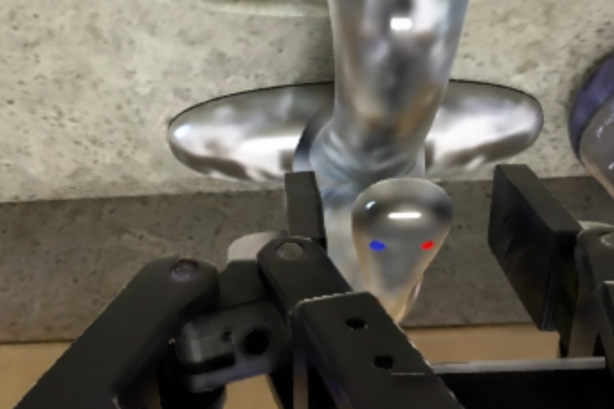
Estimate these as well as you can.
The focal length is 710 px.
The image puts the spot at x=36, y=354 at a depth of thirty centimetres.
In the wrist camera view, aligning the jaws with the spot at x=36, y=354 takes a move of thirteen centimetres to the left and eleven centimetres down.
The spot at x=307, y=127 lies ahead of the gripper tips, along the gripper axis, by twelve centimetres.
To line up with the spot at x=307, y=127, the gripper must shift left.
